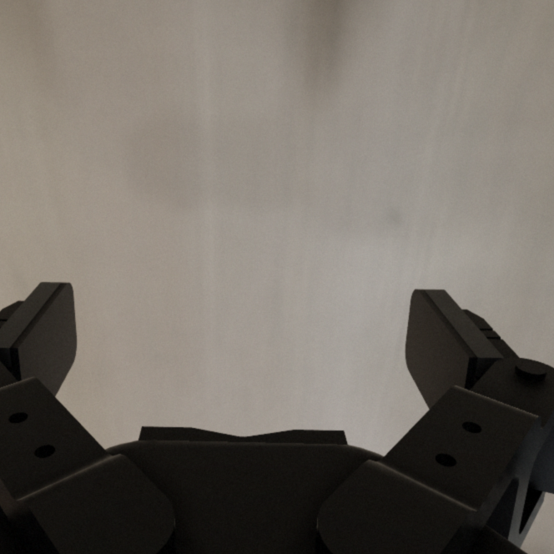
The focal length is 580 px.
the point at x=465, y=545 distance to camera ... 7cm
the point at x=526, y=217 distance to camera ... 23cm
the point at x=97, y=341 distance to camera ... 27cm
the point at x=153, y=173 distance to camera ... 22cm
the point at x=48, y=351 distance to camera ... 13cm
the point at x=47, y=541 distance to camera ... 6cm
